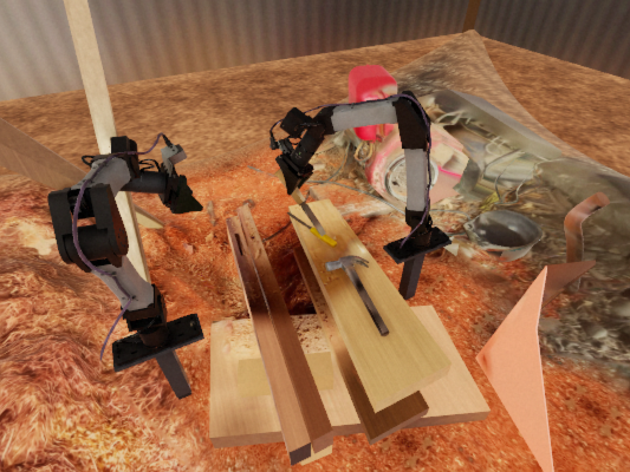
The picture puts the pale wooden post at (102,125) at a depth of 1.0 m.
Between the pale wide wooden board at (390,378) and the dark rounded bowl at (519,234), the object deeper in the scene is the dark rounded bowl.
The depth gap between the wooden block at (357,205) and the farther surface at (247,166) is 0.4 m.
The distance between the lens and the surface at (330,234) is 1.2 m.
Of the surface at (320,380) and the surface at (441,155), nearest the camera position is the surface at (320,380).
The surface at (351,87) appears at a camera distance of 1.5 m.
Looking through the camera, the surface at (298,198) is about 1.2 m away.
